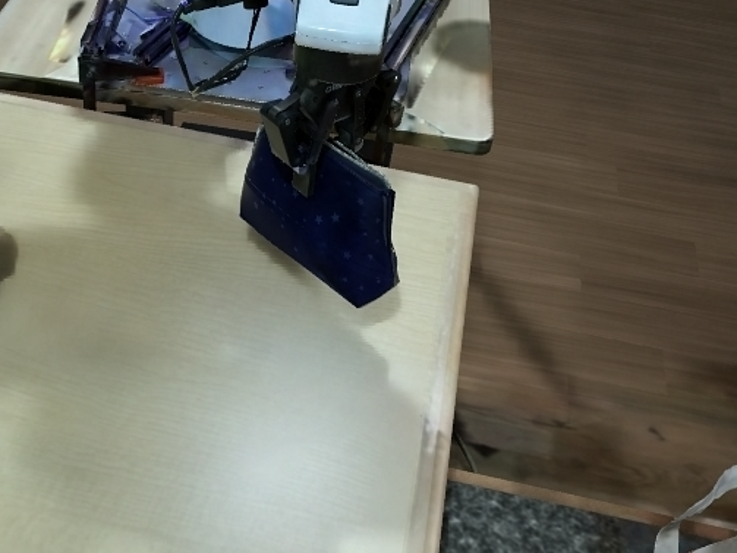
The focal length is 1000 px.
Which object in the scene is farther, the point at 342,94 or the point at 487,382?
the point at 487,382

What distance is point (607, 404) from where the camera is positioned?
6.544 feet

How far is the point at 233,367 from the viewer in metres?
0.915

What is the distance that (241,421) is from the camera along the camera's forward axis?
34.28 inches

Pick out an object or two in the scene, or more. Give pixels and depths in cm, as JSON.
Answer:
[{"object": "dark blue pouch", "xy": [365, 266], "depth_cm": 87.7}]

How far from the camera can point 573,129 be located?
269.3cm

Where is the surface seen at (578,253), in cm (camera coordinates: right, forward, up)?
(47.0, 232.0, 5.5)

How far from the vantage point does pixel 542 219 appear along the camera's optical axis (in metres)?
2.394

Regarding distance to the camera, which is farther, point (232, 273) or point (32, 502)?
point (232, 273)

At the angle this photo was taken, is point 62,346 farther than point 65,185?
No

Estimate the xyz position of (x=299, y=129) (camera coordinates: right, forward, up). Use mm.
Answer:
(-59, 852, 126)

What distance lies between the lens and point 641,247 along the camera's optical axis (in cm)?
236.6

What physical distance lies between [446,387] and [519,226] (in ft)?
4.823

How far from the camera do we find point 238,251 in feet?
3.379

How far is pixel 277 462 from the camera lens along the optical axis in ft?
2.773

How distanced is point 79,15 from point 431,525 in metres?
0.911

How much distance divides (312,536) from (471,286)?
1424 mm

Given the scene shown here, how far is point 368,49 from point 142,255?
0.398 meters
